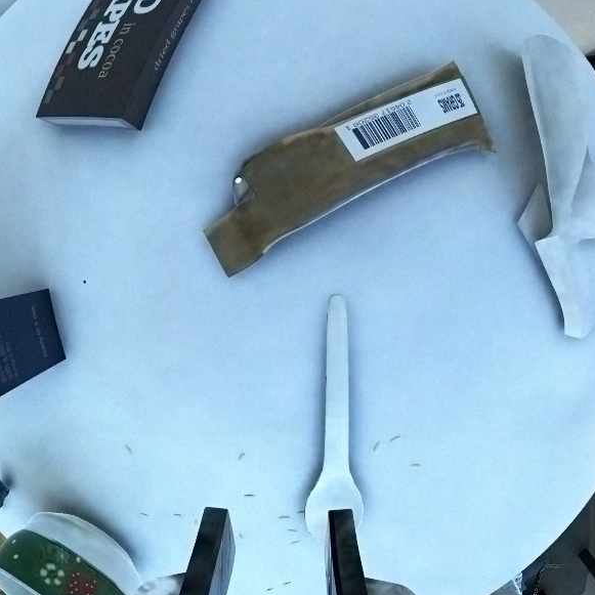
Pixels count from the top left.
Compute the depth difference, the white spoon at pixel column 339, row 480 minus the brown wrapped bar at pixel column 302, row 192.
I'd say 3.7cm.
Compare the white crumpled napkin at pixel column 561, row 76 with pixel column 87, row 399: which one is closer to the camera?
Looks like the white crumpled napkin at pixel column 561, row 76.
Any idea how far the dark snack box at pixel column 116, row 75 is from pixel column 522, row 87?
About 21.3cm.
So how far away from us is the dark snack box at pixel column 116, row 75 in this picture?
The depth is 10.5cm.
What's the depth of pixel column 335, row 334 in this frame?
Its depth is about 14.1cm.
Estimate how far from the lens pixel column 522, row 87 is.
12.2cm, roughly.
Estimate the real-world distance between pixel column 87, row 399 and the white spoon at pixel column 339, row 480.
Roughly 15.3cm.
